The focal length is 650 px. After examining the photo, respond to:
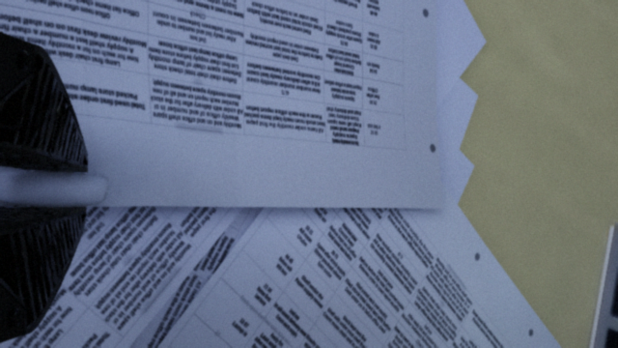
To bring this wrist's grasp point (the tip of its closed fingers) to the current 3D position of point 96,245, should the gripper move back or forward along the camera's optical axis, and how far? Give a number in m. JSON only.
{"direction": "forward", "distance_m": 0.037}

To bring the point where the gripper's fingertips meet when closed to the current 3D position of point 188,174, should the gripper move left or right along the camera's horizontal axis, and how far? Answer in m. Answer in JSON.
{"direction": "right", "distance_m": 0.028}

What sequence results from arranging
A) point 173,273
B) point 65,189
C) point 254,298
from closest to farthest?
point 65,189 < point 173,273 < point 254,298

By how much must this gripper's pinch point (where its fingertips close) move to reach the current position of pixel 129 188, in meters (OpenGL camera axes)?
(0.012, 0.000, -0.020)

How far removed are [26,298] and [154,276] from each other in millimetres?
98

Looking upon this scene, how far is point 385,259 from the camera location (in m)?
0.33

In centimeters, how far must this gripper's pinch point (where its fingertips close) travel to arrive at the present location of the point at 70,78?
3.9

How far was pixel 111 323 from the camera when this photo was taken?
0.24m

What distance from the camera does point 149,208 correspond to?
0.25 metres

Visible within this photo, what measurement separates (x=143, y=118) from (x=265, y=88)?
6.2cm

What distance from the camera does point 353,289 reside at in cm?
31.4

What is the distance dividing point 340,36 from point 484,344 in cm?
20.0

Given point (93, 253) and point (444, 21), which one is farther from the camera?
point (444, 21)

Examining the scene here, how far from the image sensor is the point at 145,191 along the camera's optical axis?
22.4cm

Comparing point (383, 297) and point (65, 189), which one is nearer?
point (65, 189)

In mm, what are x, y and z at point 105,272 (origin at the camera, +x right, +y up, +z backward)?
(-75, -36, -237)

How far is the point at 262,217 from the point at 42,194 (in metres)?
0.11

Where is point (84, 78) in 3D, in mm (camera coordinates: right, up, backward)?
(-75, 32, -214)

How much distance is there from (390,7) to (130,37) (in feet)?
0.48

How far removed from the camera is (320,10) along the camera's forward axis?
294 millimetres

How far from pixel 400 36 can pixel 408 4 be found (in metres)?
0.02

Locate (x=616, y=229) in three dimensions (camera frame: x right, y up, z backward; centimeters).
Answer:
(22.1, -4.0, -46.4)

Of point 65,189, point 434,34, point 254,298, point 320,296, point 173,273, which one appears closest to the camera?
point 65,189

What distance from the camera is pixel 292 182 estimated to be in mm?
276

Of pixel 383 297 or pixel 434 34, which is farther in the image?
pixel 434 34

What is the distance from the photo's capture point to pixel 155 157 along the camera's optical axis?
0.23 m

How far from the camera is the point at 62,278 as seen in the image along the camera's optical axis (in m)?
0.17
